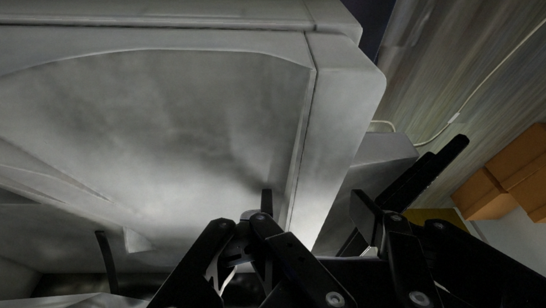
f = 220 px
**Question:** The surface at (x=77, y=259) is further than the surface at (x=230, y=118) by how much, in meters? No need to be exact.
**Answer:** 0.18

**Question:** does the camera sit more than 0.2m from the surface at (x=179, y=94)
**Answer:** no

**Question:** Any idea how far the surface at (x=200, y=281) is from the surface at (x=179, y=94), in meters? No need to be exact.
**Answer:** 0.08

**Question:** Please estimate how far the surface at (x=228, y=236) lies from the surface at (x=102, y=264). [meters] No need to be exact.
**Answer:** 0.32

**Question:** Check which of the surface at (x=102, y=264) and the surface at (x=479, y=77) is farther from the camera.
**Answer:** surface at (x=479, y=77)

